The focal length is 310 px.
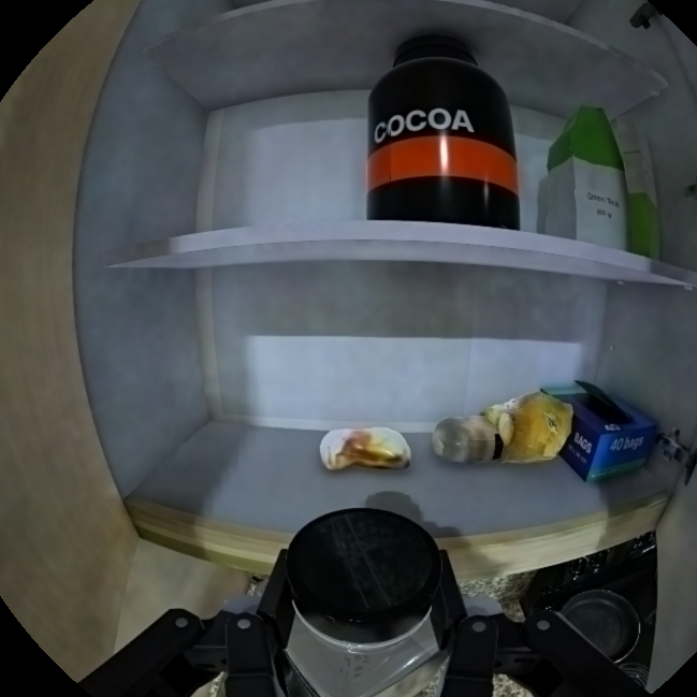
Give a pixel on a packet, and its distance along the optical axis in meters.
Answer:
(388, 455), 0.401 meters

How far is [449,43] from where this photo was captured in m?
0.238

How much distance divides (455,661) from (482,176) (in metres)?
0.340

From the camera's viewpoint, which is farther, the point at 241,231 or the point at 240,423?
the point at 240,423

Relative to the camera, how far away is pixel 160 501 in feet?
1.034

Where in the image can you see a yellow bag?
[549, 426]

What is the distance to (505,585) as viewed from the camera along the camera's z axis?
24.05 inches

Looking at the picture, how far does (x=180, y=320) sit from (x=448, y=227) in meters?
0.440

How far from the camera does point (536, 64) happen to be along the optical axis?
0.249 metres

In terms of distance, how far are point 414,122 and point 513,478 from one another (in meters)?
0.462

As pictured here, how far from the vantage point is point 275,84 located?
0.377m

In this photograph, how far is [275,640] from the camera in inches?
2.59

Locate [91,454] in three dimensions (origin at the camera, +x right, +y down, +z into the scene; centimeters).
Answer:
(-29.6, 11.9, 25.1)

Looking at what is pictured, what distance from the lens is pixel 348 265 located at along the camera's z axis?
476mm

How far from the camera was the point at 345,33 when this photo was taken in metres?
0.258

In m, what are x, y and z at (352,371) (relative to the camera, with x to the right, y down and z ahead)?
(0.007, 0.038, 0.511)

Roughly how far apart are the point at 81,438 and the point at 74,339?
10.6cm

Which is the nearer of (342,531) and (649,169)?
(342,531)

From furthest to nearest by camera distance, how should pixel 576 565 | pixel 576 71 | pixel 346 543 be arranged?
pixel 576 565 > pixel 576 71 > pixel 346 543

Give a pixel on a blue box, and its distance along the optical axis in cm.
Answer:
[618,429], 30.2 cm
